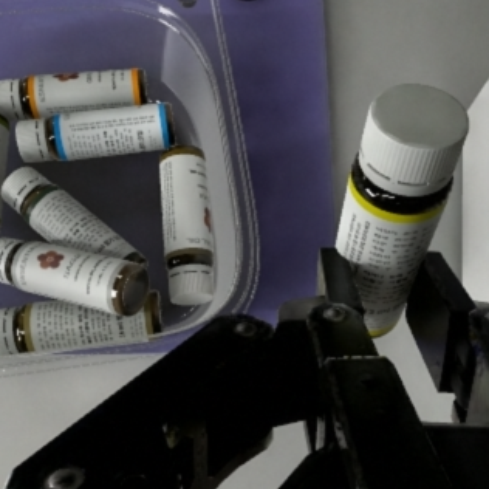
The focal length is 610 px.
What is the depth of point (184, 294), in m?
0.282
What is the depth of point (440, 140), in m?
0.124
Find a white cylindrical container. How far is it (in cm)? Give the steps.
Location: (406, 223)
Edges: (337, 238), (423, 259)
Size in the image = sqrt((423 - 337)^2 + (259 - 238)^2) = 89 px
True size: about 2.2 cm
Depth = focal length * true size / size in the image = 610 * 2.2 / 89 = 15.1 cm
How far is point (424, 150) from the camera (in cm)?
12.3
